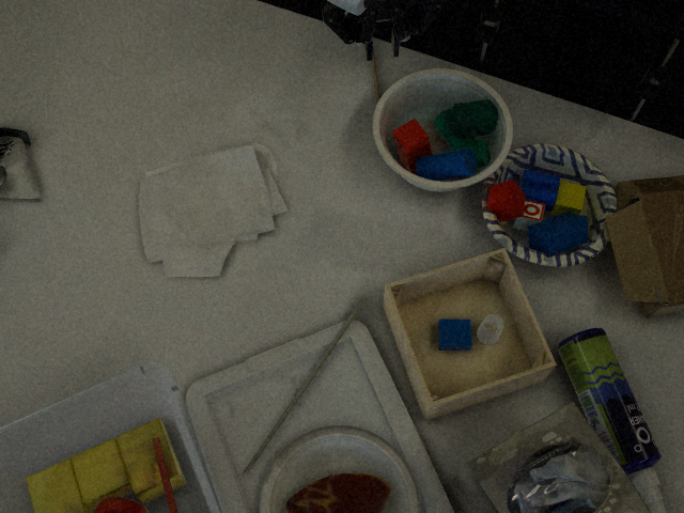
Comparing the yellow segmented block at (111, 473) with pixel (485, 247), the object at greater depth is pixel (485, 247).
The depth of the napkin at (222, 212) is 91.7 cm.
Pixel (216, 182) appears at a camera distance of 93.0 cm.
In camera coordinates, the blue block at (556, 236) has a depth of 85.3 cm.
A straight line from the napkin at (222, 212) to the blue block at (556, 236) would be 36.5 cm long.
